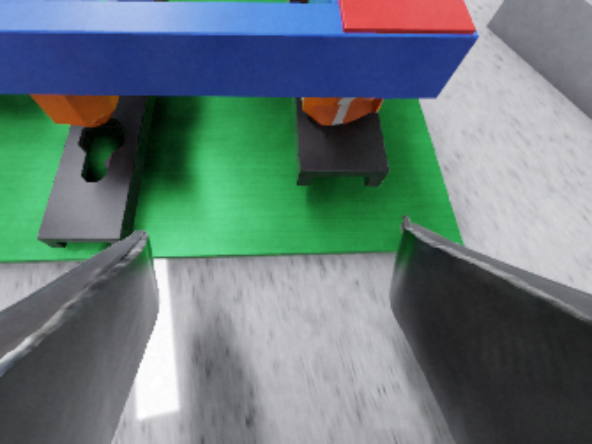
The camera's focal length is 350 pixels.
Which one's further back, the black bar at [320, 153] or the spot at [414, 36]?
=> black bar at [320, 153]
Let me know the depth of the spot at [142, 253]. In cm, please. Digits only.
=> 6.8
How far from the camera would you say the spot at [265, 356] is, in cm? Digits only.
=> 11.9
